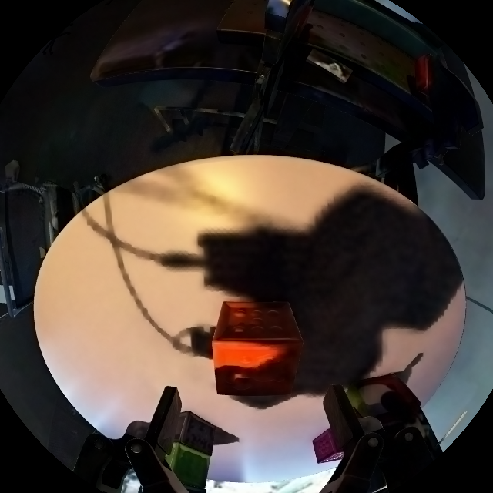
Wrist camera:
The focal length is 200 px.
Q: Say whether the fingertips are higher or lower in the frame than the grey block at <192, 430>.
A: Higher.
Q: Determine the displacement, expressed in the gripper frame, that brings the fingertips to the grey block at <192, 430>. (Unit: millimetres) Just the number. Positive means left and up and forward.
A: [+73, -165, +34]
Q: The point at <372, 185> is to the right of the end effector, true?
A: Yes.
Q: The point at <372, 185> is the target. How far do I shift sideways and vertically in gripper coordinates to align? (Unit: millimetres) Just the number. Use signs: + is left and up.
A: [-100, +124]
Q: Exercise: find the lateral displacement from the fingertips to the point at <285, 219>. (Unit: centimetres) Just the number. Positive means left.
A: -2.4
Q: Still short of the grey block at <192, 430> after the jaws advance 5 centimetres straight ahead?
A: No.
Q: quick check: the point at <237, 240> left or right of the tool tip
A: left
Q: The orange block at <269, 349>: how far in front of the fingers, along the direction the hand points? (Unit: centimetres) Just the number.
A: 1.0
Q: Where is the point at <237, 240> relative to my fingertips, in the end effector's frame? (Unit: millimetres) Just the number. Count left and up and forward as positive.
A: [+11, +76, +63]
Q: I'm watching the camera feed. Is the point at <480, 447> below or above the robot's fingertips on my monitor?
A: Below.
